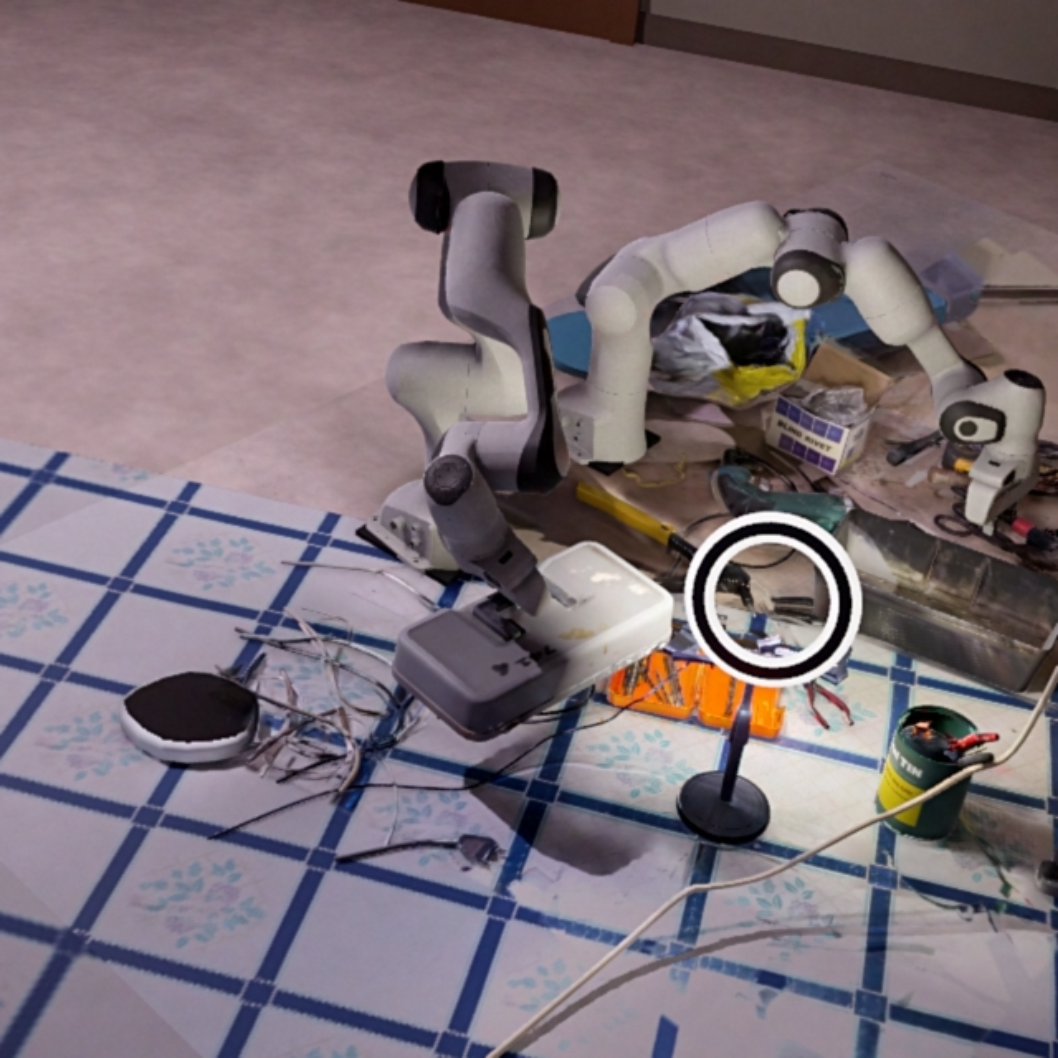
check: width of the blind rivet box near (x=830, y=457) < 0.2 metres? (yes/no) Yes
How far away from the viewer does the ring lamp near (x=726, y=805) sit? 2.41 metres
Determine the distance from the blind rivet box near (x=830, y=457) to the grey rounded box near (x=481, y=643). 1.07 metres
